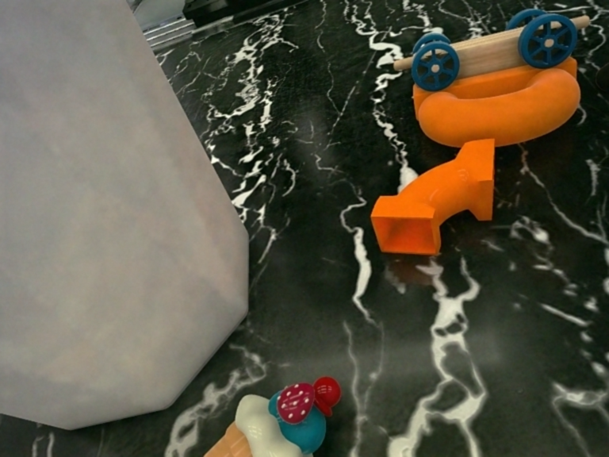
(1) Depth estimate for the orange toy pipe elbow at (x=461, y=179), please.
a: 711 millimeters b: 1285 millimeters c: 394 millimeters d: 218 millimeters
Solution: d: 218 millimeters
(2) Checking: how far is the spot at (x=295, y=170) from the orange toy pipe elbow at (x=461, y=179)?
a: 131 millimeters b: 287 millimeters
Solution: a: 131 millimeters
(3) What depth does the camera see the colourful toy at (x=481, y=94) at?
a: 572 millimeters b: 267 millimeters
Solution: b: 267 millimeters
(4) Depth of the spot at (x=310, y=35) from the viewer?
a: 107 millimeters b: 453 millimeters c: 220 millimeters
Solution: b: 453 millimeters
